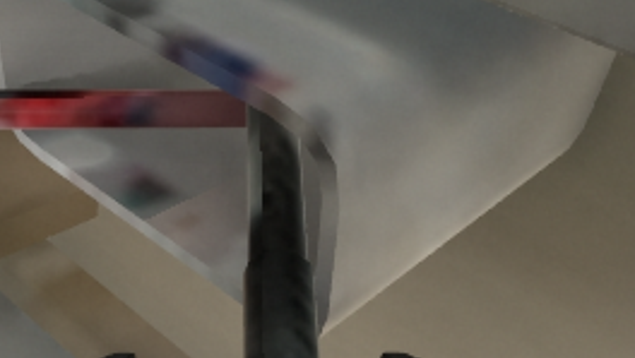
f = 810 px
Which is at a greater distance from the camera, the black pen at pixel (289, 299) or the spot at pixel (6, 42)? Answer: I think the spot at pixel (6, 42).
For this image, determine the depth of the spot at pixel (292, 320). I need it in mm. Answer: Its depth is about 109 millimeters.
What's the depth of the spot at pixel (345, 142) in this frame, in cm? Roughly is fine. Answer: The camera is 11 centimeters from the spot at pixel (345, 142).
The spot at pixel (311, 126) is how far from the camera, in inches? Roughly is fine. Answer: I'd estimate 4 inches.
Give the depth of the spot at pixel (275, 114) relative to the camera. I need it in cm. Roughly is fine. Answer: Estimated at 11 centimeters.
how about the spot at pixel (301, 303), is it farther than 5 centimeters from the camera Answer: Yes.
